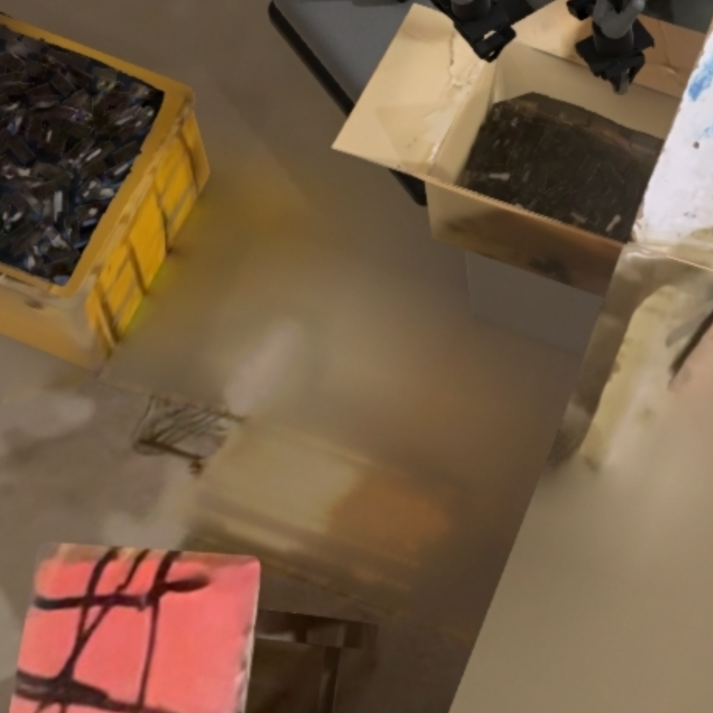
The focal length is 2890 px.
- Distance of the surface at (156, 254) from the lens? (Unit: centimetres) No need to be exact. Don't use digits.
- four hundred ninety-nine centimetres
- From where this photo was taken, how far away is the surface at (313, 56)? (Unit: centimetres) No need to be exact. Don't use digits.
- five hundred five centimetres
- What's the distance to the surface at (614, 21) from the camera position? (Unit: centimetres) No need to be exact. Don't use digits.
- four hundred fourteen centimetres
